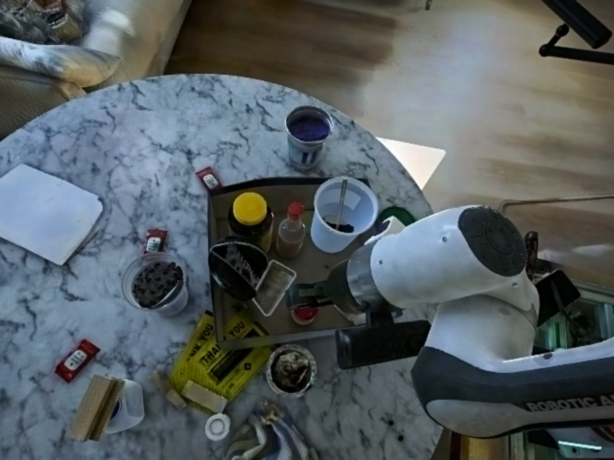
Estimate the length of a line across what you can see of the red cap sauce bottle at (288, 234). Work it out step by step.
Real size ~ 4.8 cm
Opposite edges: (278, 233), (304, 237)
Size in pixels = sqrt((304 - 278)**2 + (237 - 233)**2) = 26 px
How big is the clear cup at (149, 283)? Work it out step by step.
Real size ~ 9.8 cm
Opposite edges: (120, 283), (185, 283)
Size in pixels = 185 - 120 = 65 px
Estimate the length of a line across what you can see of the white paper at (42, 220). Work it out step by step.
Real size ~ 15.4 cm
Opposite edges: (28, 250), (62, 180)
Size in pixels = sqrt((62 - 28)**2 + (250 - 180)**2) = 78 px
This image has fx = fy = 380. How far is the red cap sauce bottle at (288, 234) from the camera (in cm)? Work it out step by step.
Depth = focal length * real size / size in pixels = 380 * 4.8 / 26 = 70.2 cm
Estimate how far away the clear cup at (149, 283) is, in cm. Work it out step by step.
Depth = focal length * real size / size in pixels = 380 * 9.8 / 65 = 57.3 cm
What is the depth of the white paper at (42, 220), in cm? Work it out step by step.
Depth = focal length * real size / size in pixels = 380 * 15.4 / 78 = 75.0 cm
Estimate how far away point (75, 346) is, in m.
0.654
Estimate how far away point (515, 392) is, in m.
0.291
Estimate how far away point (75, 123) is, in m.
0.830
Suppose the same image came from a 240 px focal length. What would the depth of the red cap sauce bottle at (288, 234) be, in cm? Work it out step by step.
Depth = focal length * real size / size in pixels = 240 * 4.8 / 26 = 44.3 cm
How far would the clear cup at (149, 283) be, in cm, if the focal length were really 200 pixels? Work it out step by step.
Depth = focal length * real size / size in pixels = 200 * 9.8 / 65 = 30.2 cm
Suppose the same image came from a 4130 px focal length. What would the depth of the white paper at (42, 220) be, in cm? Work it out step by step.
Depth = focal length * real size / size in pixels = 4130 * 15.4 / 78 = 815.4 cm
